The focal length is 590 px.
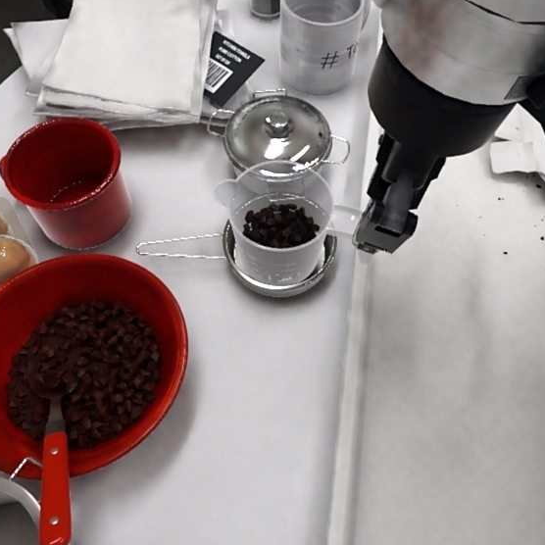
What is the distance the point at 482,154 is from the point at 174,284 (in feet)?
1.074

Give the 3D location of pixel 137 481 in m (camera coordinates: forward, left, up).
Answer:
(0.445, 0.097, -0.151)

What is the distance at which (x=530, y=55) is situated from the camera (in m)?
0.225

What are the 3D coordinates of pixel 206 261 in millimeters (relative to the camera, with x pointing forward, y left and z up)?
(527, 58, 10)

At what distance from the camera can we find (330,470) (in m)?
0.448

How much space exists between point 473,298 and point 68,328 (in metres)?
0.337

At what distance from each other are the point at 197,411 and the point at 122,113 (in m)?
0.272

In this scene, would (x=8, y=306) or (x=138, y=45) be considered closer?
(x=8, y=306)

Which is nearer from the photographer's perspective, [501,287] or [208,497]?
[208,497]

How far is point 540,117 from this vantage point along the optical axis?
0.265 meters

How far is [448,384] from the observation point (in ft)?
1.547

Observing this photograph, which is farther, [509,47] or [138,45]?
[138,45]

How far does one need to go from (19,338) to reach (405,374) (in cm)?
30.4

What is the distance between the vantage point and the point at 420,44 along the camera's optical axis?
0.788 ft

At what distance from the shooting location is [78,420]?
446 mm

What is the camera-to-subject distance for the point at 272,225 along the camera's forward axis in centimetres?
49.7

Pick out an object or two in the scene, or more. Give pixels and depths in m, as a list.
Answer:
- grey mug [319,9]: 0.607 m
- folded towels [123,51]: 0.552 m
- red bowl [4,315]: 0.460 m
- small grey shaker [264,1]: 0.648 m
- piled cloth [49,107]: 0.539 m
- pot lid [303,124]: 0.531 m

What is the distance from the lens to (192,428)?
1.516 feet
